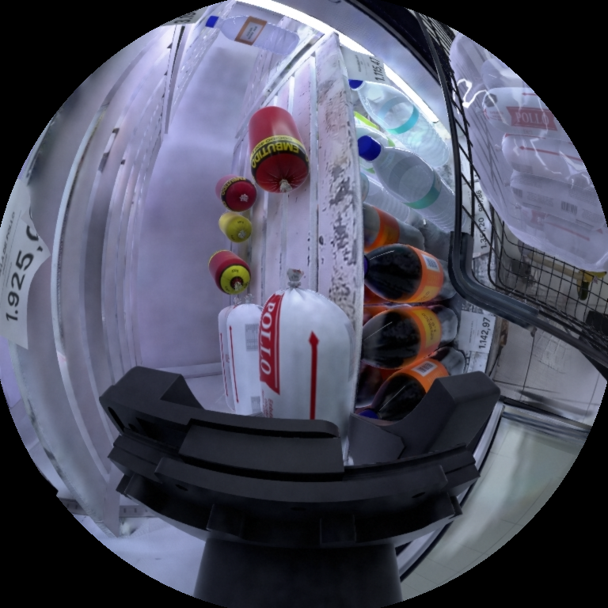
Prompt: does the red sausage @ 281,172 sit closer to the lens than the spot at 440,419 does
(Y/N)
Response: N

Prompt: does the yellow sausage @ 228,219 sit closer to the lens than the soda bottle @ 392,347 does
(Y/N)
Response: N

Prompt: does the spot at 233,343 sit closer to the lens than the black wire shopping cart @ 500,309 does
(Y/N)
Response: N

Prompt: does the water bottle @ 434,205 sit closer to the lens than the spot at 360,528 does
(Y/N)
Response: N

